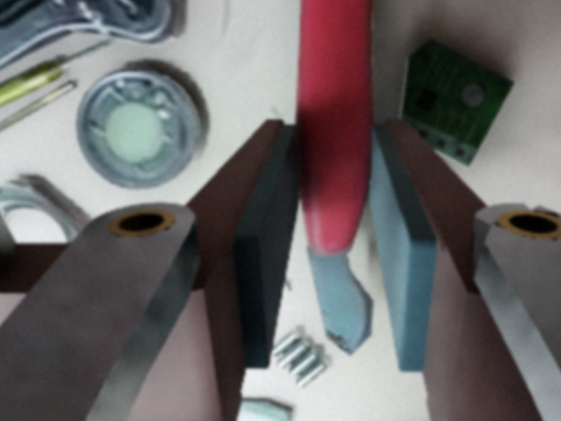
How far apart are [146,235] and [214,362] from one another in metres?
0.01

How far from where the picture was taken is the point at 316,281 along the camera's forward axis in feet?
0.37

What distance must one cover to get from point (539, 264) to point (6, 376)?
35mm

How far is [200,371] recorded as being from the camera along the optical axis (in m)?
0.04

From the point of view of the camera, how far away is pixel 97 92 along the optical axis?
13.1 cm

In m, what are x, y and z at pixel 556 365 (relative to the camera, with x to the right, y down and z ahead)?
(0.015, 0.008, 0.024)

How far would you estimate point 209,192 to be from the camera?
65 millimetres

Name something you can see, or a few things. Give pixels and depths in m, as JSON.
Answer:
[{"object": "small green block", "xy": [454, 104], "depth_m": 0.121}, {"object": "grey watch case", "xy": [128, 151], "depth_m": 0.132}]

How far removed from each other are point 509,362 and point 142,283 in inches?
1.26

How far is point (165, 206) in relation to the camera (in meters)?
0.05

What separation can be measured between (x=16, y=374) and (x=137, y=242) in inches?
0.62

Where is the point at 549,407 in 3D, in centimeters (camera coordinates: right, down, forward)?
(1.5, 1.1, 2.4)

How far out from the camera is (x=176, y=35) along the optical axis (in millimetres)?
132

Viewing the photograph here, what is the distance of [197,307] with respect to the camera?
0.04m

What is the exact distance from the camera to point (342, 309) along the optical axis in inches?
4.46
